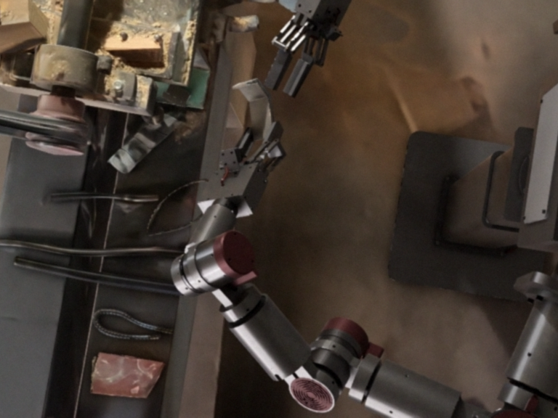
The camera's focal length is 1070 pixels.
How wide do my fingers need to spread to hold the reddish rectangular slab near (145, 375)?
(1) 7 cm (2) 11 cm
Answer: (1) 7 cm
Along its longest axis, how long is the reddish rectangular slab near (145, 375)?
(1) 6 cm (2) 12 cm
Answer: (2) 12 cm
